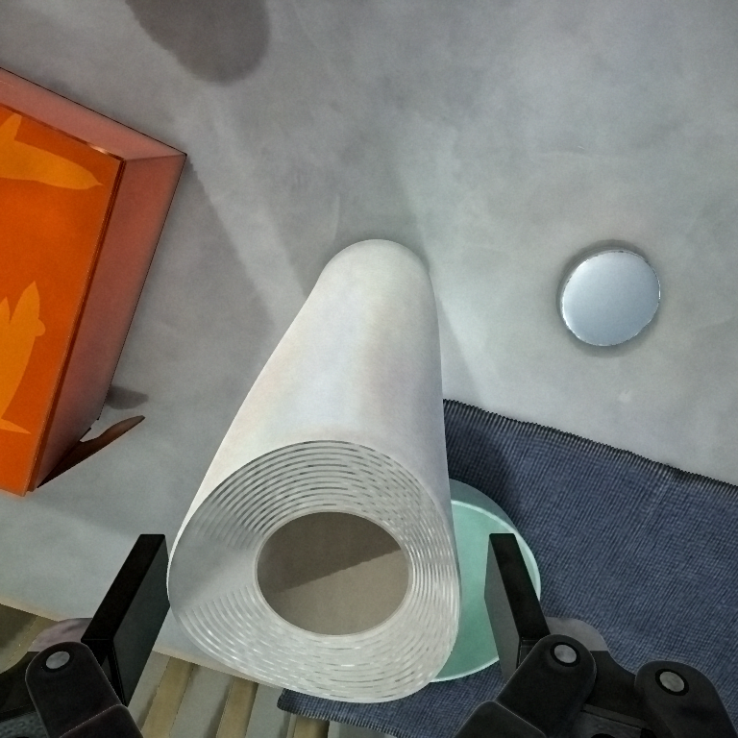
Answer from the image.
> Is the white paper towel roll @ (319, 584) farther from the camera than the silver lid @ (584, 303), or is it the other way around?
The silver lid.
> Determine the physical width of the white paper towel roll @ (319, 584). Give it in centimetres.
6.6 cm.
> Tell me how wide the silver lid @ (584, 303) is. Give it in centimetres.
6.2 cm.
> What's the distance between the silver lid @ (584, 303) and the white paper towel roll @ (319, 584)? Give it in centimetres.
28.0 cm.
